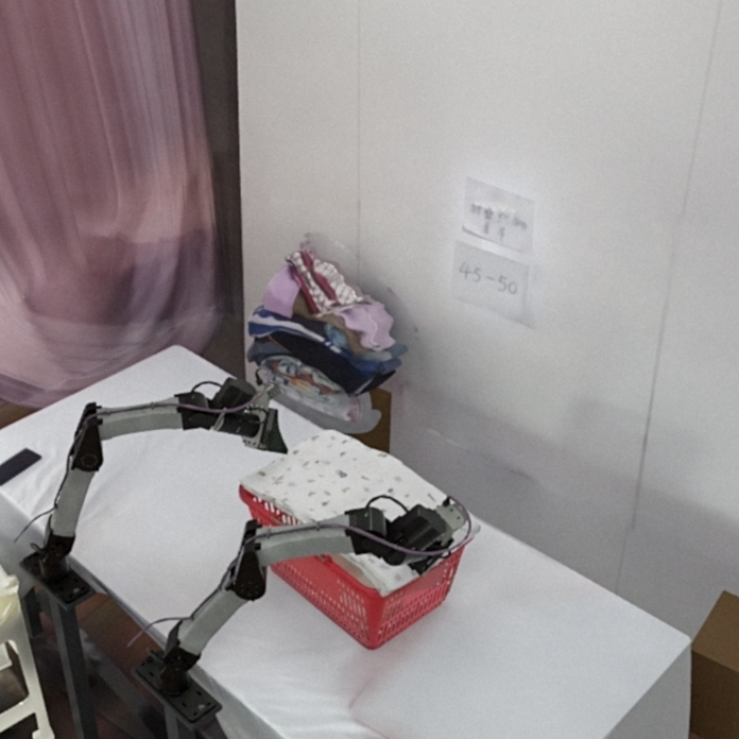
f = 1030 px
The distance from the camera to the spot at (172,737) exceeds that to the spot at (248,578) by 0.29 m.
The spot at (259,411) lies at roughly 2.36 m from the camera.
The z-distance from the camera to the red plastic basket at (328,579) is 2.23 m.
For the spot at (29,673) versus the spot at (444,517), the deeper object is the spot at (29,673).
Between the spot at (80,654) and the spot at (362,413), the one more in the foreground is the spot at (80,654).
